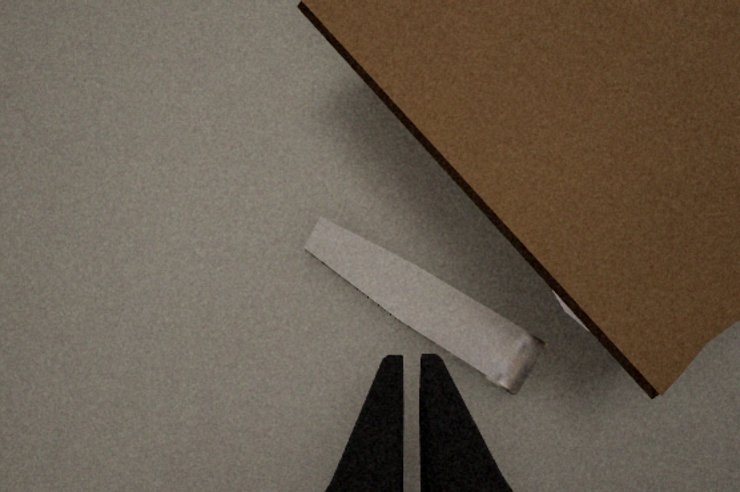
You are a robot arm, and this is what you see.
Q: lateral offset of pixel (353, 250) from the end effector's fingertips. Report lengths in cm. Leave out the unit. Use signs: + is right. -1.4
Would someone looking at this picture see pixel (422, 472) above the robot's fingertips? no
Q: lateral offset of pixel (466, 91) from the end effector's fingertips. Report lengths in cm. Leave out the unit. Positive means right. 1.1
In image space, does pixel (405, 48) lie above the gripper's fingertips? yes
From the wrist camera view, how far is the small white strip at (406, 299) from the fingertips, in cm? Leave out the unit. 4.4
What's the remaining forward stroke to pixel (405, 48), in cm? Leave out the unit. 5.3
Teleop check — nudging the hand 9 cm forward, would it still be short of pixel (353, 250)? no
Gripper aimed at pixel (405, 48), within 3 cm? no
